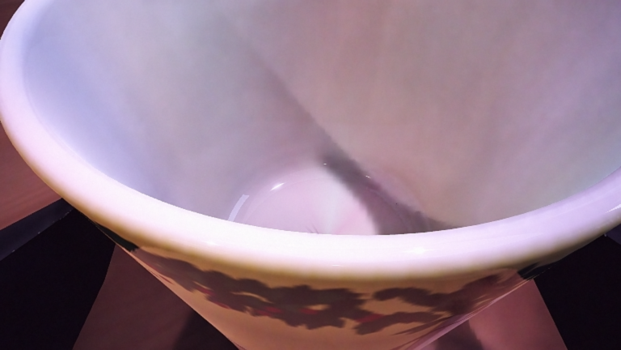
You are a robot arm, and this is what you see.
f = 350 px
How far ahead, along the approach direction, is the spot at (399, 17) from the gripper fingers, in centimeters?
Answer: about 2.8cm
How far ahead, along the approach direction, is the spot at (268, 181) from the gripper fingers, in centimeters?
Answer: about 3.1cm
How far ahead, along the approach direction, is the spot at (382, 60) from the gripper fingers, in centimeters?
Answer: about 3.1cm
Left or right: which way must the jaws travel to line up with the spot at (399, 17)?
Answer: right
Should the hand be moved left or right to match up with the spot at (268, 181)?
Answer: left
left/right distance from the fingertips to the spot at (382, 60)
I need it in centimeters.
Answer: 1.7cm right
